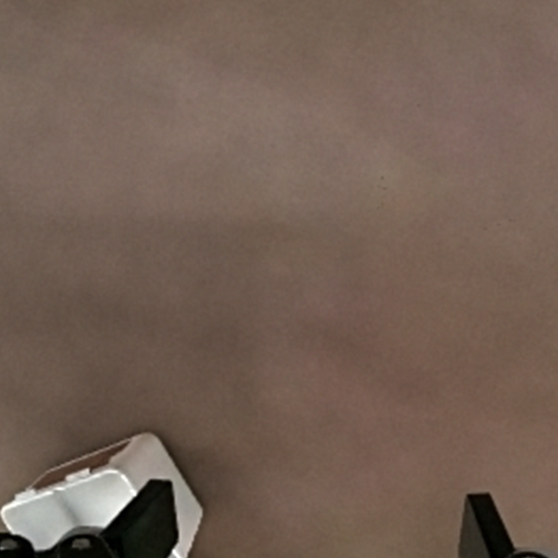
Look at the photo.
I'd like the distance from the camera to the surface at <480, 329>. No need to be exact. Answer in a sentence.
The surface at <480, 329> sits about 53 centimeters away.
Calculate the distance from the surface at <497, 50> to the surface at <143, 322>. No need to be exact. Answer in a sentence.
That's roughly 47 centimeters.
Relative to the camera, is the surface at <497, 50> farther off than the surface at <512, 550>? Write 1 for yes and 0 for no.
1
